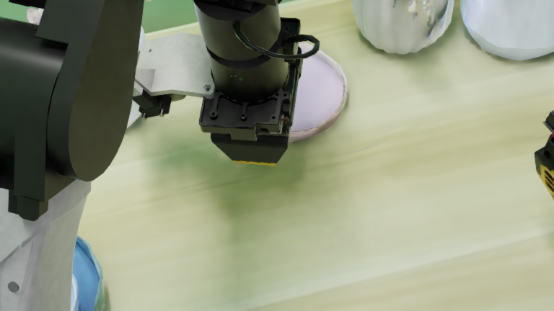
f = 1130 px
<question>i need the depth for the point at column 526, row 87
Answer in a sentence.</question>
<answer>The depth is 100.8 cm.</answer>
<question>Answer this for the image: the point at column 203, row 209 closer to the camera than the point at column 39, row 276? Yes or no?</question>
<answer>No.</answer>
<question>Is the point at column 388, row 156 located more distant from the camera compared to the point at column 55, row 172? Yes or no?</question>
<answer>Yes.</answer>
